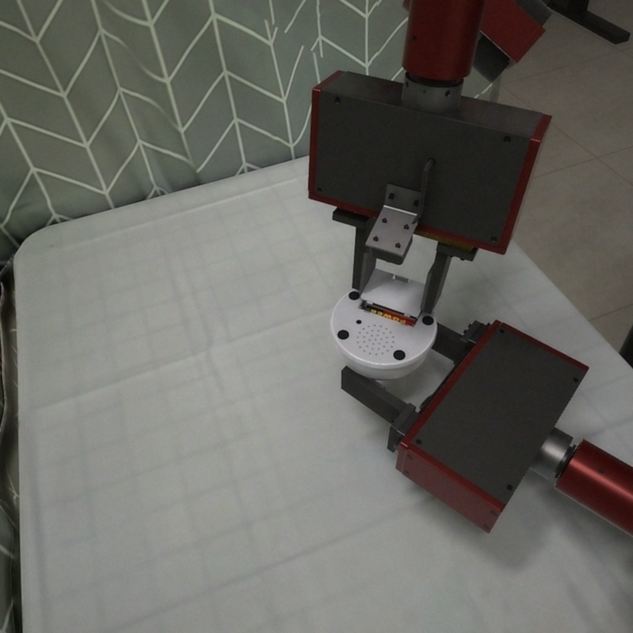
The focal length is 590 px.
In terms of depth, which comes first from the camera: the white battery cover at (379, 287) or the surface at (99, 377)?
(A) the surface at (99, 377)
(B) the white battery cover at (379, 287)
(B) the white battery cover at (379, 287)
Judge whether the surface at (220, 435) lies more than 140 cm away from the camera.
(A) Yes
(B) No
(B) No
Am I right that the surface at (580, 144) is closer to the camera than the surface at (501, 232), or not?
(A) No
(B) Yes
(A) No
